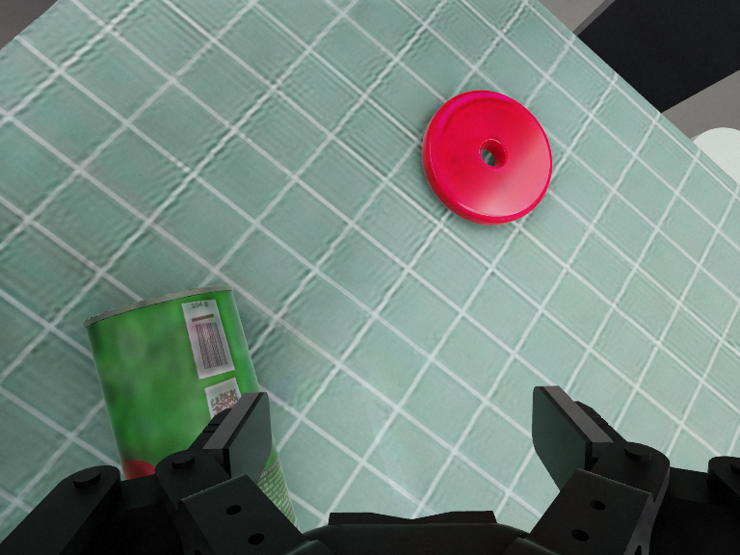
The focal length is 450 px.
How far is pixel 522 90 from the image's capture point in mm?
338

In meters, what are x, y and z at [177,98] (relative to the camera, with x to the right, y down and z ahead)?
(-0.119, -0.110, 0.276)

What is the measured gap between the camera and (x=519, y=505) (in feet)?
0.971

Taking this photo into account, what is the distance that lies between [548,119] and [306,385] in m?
0.264

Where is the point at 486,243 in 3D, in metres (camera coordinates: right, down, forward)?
(0.082, -0.024, 0.314)

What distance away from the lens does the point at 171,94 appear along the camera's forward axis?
27.5cm

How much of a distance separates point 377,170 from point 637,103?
0.760ft

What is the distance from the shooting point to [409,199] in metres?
0.305

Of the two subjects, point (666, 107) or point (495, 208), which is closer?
point (495, 208)

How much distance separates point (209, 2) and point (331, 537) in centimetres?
32.1

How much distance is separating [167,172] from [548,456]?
0.250m

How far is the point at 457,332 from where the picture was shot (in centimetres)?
30.1

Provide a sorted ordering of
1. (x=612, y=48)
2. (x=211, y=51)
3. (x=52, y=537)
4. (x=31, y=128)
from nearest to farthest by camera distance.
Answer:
(x=52, y=537) → (x=31, y=128) → (x=211, y=51) → (x=612, y=48)

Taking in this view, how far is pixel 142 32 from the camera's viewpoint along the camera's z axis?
0.276 m

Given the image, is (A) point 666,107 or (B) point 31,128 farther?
(A) point 666,107

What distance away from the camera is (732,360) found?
1.161 feet

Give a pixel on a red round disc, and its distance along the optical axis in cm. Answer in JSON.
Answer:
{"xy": [461, 163], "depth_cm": 30.1}

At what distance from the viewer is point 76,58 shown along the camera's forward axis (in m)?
0.265
